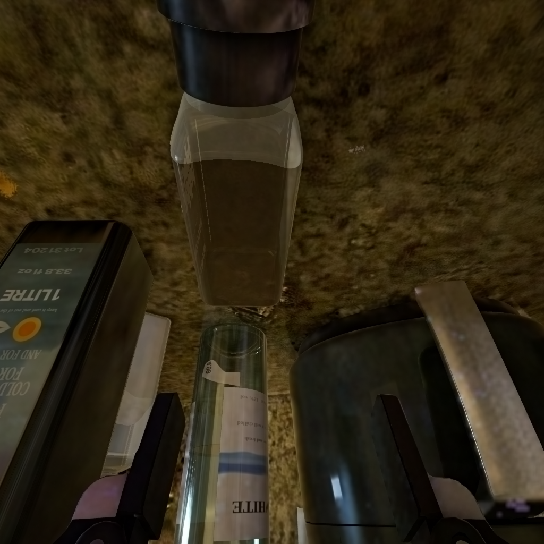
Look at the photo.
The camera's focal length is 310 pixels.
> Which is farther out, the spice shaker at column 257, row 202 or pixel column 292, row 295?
pixel column 292, row 295
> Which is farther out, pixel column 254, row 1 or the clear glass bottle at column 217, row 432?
clear glass bottle at column 217, row 432
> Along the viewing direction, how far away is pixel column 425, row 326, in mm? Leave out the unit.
263
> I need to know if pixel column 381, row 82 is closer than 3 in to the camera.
No.
